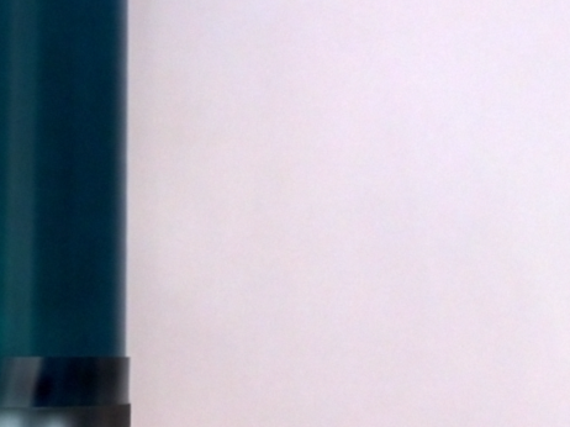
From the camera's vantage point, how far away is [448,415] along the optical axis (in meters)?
0.191

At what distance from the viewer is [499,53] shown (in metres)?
0.195

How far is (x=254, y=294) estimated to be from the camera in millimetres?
192

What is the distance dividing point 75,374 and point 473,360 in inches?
4.78

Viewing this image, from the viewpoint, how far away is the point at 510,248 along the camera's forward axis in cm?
19.3

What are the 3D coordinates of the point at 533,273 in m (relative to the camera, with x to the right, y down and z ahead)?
(0.032, 0.008, 0.193)

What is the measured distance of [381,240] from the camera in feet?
0.633

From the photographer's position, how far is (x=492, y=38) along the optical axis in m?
0.195

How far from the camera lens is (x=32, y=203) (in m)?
0.076

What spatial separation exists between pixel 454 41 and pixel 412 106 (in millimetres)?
10

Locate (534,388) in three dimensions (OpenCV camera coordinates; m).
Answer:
(0.032, 0.022, 0.191)

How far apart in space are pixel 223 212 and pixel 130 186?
13mm

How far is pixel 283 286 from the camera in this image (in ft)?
0.631

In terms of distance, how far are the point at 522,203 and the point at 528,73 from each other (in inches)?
0.66

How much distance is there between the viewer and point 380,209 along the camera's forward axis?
193 millimetres

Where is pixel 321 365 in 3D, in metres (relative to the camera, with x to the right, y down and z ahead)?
(0.005, 0.019, 0.191)

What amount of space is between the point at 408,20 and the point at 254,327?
0.146 ft
